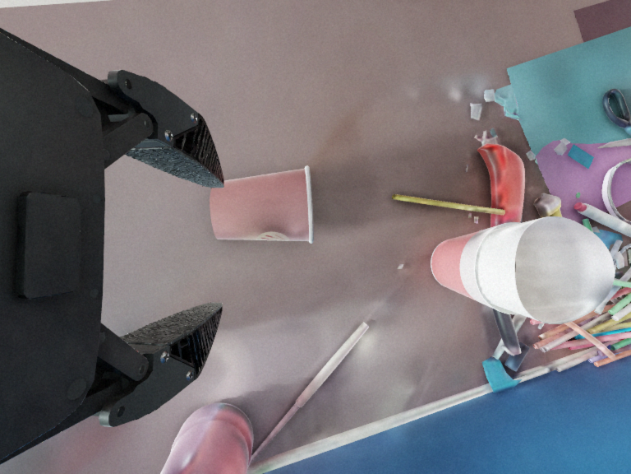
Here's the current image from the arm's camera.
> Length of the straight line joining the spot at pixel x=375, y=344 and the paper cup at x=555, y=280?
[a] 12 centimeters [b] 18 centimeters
[b] 18 centimeters
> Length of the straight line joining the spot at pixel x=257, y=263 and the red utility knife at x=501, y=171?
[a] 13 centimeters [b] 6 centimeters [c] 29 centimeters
[c] 29 centimeters
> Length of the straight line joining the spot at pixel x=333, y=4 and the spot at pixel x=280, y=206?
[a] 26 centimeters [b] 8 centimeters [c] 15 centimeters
[a] 26 centimeters
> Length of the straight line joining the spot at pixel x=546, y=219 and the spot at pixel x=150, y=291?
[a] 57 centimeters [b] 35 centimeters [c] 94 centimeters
[b] 35 centimeters
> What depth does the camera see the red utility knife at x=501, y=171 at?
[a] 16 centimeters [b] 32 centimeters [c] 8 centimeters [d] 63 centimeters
[b] 32 centimeters
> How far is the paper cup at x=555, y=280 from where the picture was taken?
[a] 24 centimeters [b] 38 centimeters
[a] 24 centimeters
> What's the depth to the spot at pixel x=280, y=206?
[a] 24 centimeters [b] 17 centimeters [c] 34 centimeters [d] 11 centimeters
[a] 24 centimeters
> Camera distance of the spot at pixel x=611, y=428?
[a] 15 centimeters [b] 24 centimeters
[b] 24 centimeters
